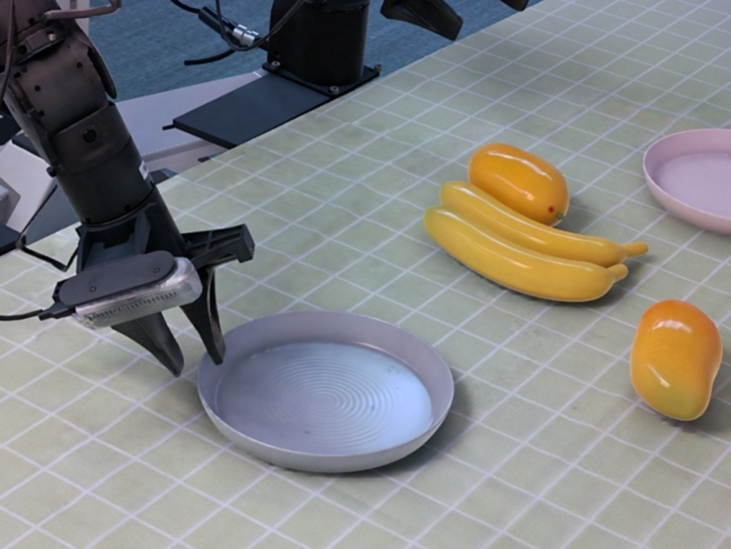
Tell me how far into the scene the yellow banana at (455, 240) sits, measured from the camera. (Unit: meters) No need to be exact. 1.4
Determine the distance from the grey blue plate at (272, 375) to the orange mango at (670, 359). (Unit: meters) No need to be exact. 0.3
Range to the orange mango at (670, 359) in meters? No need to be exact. 1.2
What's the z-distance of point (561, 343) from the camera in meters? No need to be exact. 1.3
